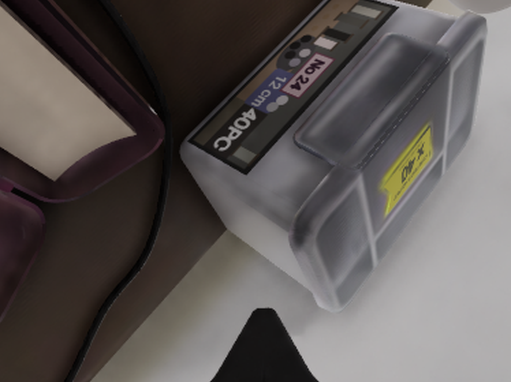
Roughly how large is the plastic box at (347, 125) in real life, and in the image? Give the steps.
Real span ≈ 14.4 cm
Edge pixels: (247, 244), (443, 13)
Span in the image = √((443 − 247)² + (244 − 13)²) = 303 px
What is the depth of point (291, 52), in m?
0.245
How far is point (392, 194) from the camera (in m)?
0.233
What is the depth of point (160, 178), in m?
0.232
